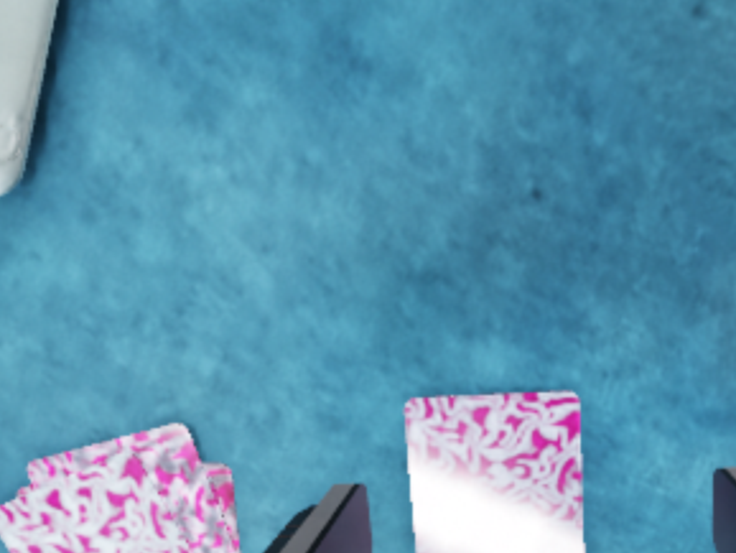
Range to the pink card at pixel (518, 518)? Roughly is fine.
Its depth is about 18 cm.
Estimate the camera's range to the spot at pixel (533, 233). Roughly is fine.
It's 18 cm away.
When you look at this photo, can you tell me which of the two, the spot at pixel (225, 133) or the spot at pixel (688, 322), is positioned farther away from the camera that took it?
The more distant is the spot at pixel (225, 133).
Determine whether the spot at pixel (732, 360) is positioned at a distance of less than 8 cm from the camera. (yes/no)
No.
